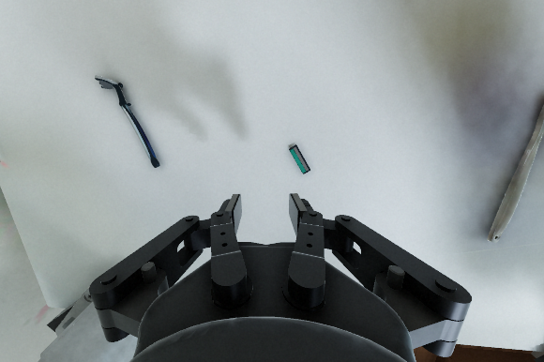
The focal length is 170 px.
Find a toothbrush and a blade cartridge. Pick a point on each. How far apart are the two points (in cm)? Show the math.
Toothbrush: pixel (510, 194), depth ≈ 20.8 cm
Blade cartridge: pixel (305, 167), depth ≈ 22.3 cm
Gap across the image ≈ 24.4 cm
Depth gap = 22.3 - 20.8 = 1.5 cm
Total distance = √(gap across the image² + depth gap²) = √(24.4² + 1.5²) = 24.4 cm
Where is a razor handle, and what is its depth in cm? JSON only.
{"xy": [139, 131], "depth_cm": 22.4}
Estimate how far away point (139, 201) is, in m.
0.261
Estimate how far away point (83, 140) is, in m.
0.244
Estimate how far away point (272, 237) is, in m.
0.259
